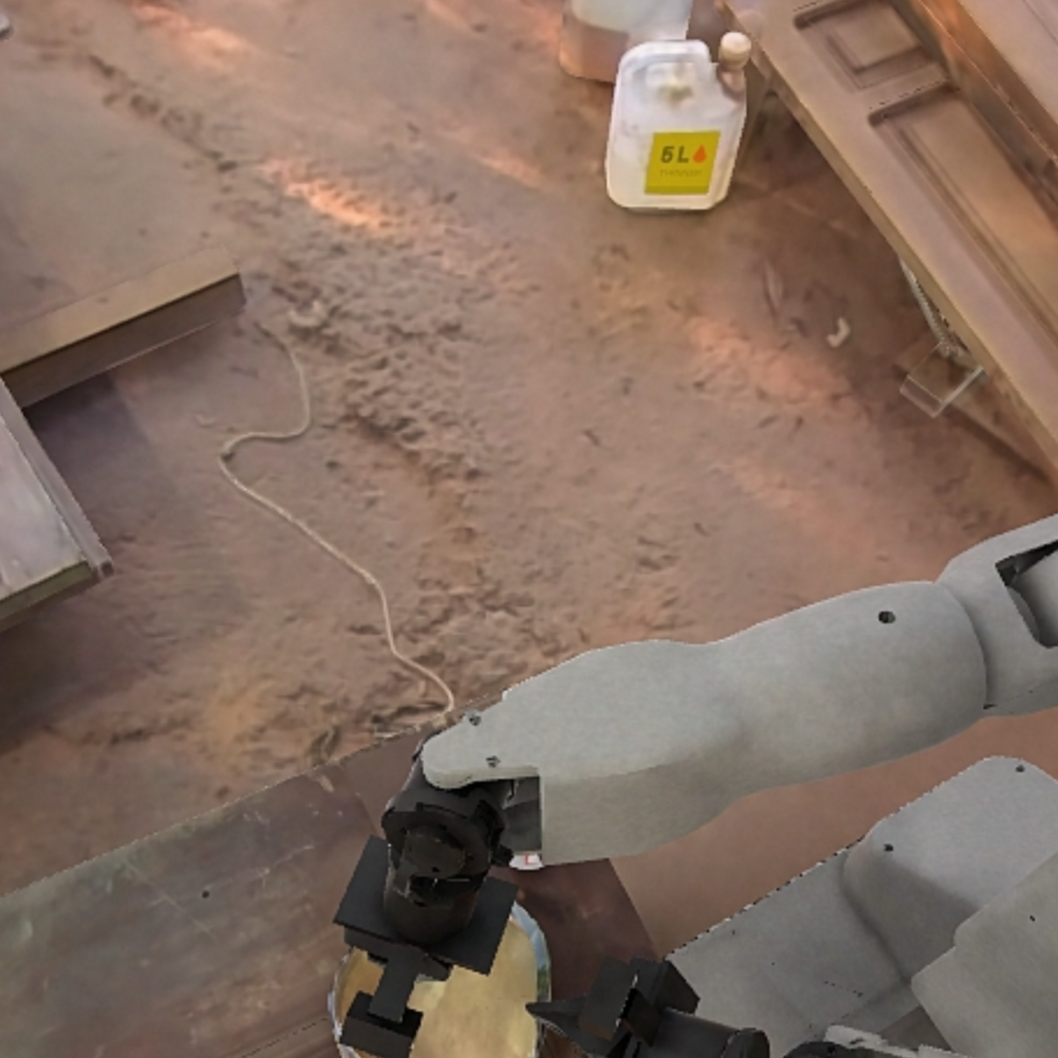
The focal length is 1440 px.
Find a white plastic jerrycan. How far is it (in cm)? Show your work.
Location: (663, 117)
Edges: (611, 117), (741, 133)
Apparent size = √((741 - 611)² + (133 - 117)²) = 131 px
Physical size ≈ 19.4 cm
Distance from the camera = focal length × physical size / apparent size = 1440 × 19.4 / 131 = 213.3 cm
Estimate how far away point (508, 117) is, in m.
2.360
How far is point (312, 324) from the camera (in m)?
2.173
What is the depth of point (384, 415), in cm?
211.4
